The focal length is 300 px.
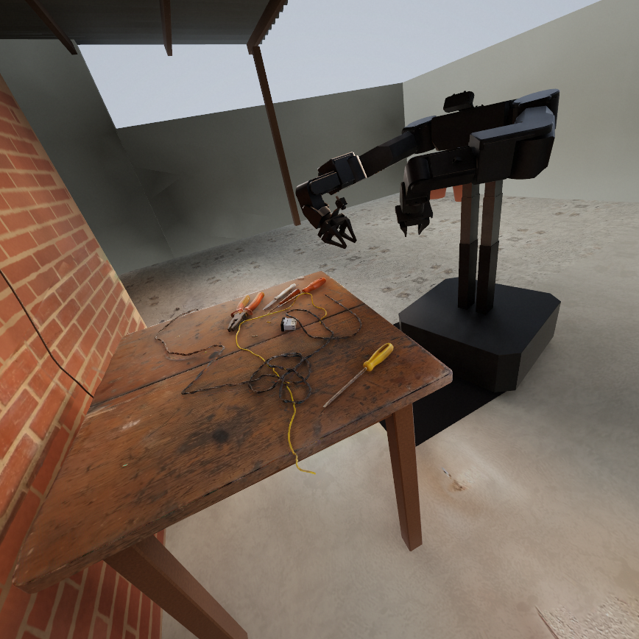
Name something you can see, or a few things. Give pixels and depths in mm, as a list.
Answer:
- dark twisted cable (285, 355): 693 mm

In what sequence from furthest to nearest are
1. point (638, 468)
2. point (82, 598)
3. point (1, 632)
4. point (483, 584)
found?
point (638, 468) > point (483, 584) > point (82, 598) > point (1, 632)

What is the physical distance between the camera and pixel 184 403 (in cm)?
63.9

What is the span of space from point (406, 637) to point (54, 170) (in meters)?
2.232

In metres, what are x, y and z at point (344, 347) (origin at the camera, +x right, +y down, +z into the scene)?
(0.063, 0.063, 0.683)

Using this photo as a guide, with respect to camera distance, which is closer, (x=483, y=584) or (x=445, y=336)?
(x=483, y=584)

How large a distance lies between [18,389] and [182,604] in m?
0.605

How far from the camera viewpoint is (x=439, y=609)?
799 millimetres

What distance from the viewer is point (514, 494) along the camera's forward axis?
981 millimetres

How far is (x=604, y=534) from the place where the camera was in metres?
0.841

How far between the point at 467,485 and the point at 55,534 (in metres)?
1.106

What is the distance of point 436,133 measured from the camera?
1095mm

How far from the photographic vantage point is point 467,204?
49.37 inches

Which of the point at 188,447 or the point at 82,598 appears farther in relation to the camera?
the point at 82,598

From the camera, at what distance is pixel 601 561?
797mm

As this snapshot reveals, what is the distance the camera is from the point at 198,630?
685mm

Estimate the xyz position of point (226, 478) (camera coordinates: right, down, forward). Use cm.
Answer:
(-13.8, 24.1, 46.7)

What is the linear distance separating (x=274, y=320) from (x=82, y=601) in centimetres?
73.9
